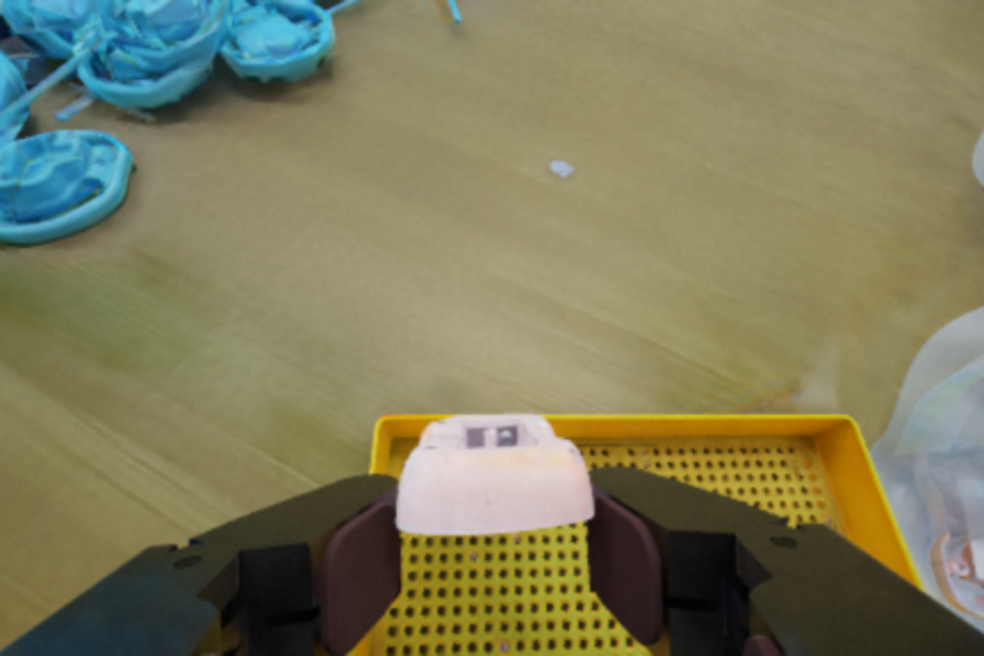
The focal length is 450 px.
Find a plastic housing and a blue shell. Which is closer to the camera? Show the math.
Plastic housing: at (502, 481), depth ~ 11.4 cm
Blue shell: at (26, 192), depth ~ 28.8 cm
Depths: 11.4 < 28.8
Closer: plastic housing
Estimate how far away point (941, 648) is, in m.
0.062
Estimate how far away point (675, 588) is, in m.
0.102
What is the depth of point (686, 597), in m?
0.102
